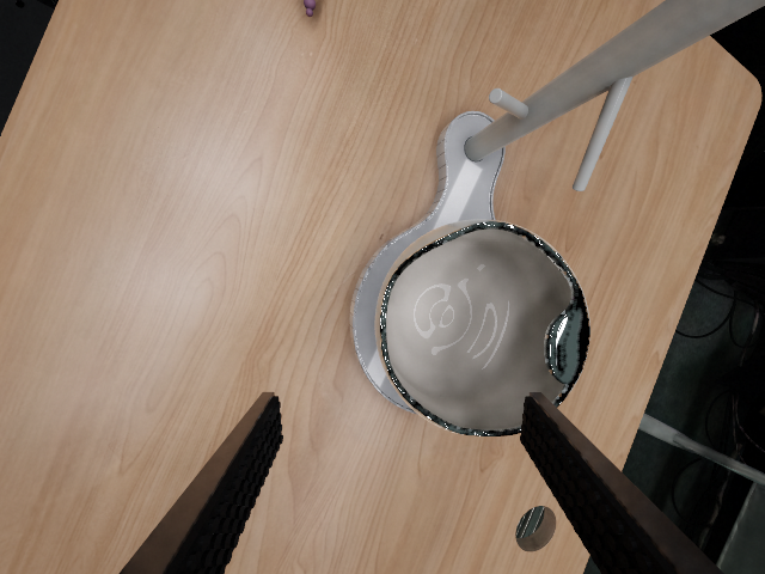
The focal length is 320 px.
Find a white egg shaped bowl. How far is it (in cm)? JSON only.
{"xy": [467, 284], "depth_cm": 26.0}
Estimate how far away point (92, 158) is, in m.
0.209
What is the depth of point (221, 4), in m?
0.220
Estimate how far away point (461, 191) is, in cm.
26.2
